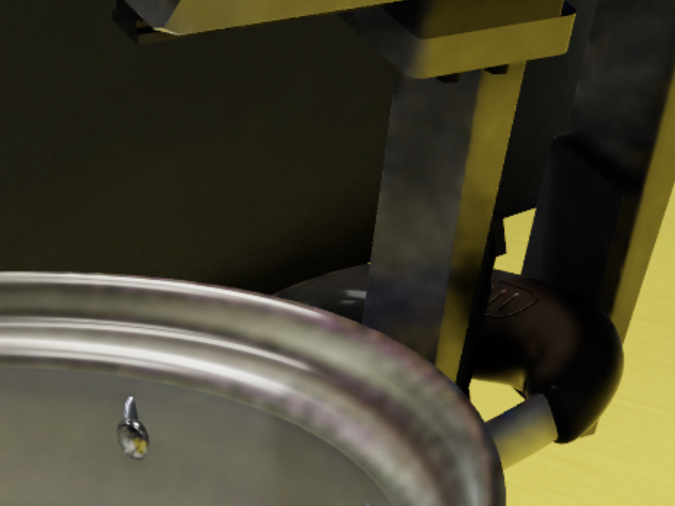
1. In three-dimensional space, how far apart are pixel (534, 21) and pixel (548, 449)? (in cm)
39.7
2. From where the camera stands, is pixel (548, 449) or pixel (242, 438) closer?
pixel (242, 438)
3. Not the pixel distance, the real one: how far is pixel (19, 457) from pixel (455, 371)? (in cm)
8.9
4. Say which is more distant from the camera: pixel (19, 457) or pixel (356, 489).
pixel (19, 457)
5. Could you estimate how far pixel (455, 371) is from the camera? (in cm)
36.0
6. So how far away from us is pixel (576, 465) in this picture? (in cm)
68.3
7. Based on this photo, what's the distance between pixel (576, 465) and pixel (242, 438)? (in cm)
33.0
